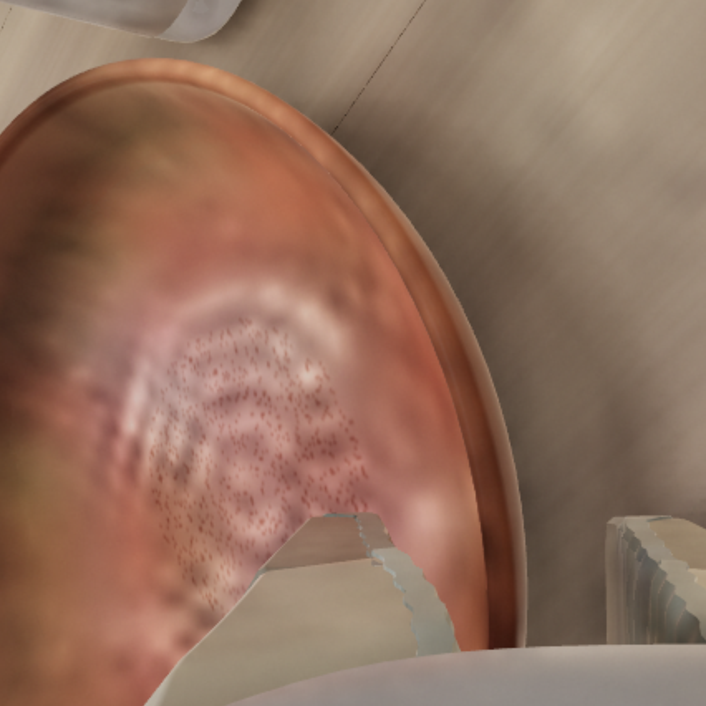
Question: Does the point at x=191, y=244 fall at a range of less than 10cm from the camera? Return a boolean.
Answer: False

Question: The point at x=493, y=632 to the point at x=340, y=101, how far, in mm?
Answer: 139mm.

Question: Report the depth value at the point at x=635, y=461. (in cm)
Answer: 17.9cm.

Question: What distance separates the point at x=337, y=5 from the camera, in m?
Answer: 0.224m.

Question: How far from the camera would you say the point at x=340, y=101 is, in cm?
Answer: 22.5cm.

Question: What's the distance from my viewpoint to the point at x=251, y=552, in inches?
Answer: 9.7in.

